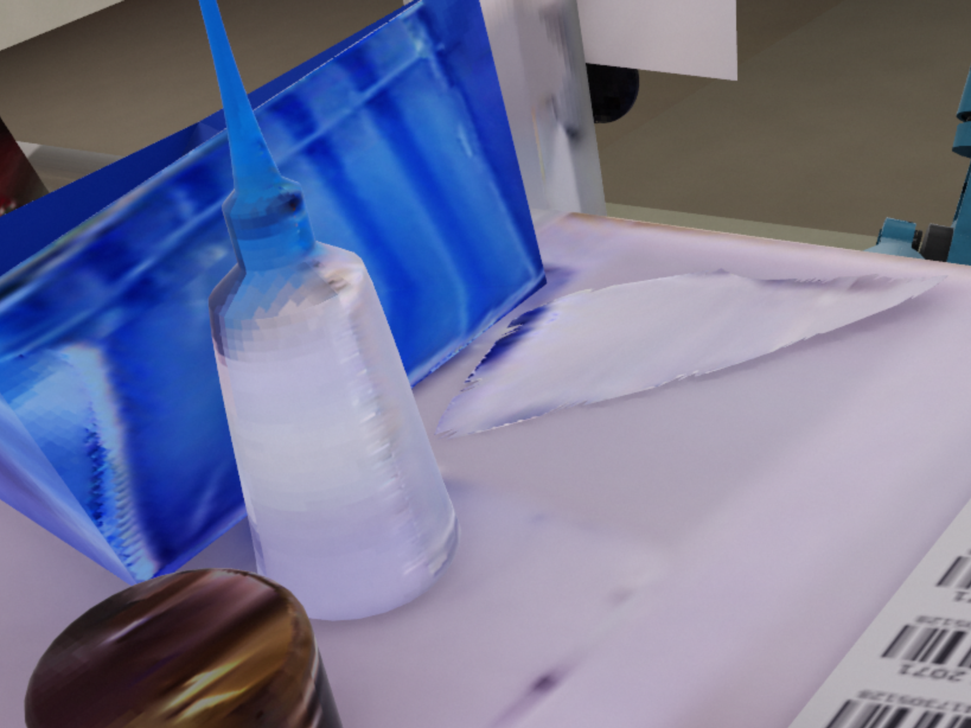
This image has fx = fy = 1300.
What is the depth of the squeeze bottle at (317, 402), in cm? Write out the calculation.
Real size ~ 10.3 cm
Opposite edges: (279, 268), (377, 613)
Size in the image = sqrt((377 - 279)**2 + (613 - 268)**2) = 359 px
Distance = focal length * real size / size in the image = 1300 * 10.3 / 359 = 37.3 cm
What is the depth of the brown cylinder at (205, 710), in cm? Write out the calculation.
Real size ~ 7.2 cm
Opposite edges: (25, 710), (337, 710)
Size in the image = 337 - 25 = 312 px
Distance = focal length * real size / size in the image = 1300 * 7.2 / 312 = 30.0 cm
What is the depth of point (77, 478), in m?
0.372
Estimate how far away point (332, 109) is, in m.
0.430
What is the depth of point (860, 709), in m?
0.295
